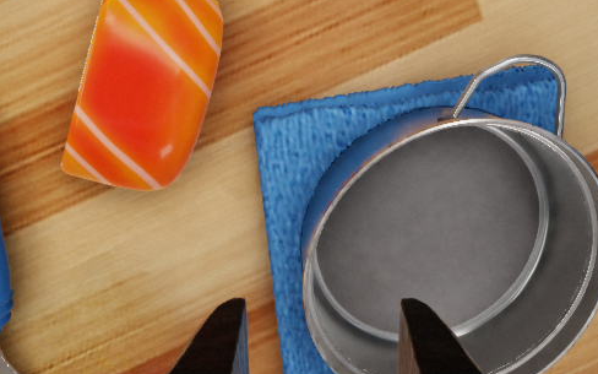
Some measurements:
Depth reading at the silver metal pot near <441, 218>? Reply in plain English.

Roughly 22.9 cm.

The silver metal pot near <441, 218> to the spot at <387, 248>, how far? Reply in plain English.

My estimate is 2.1 cm.

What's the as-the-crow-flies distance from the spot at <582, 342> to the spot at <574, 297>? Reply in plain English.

That's roughly 6.7 cm.

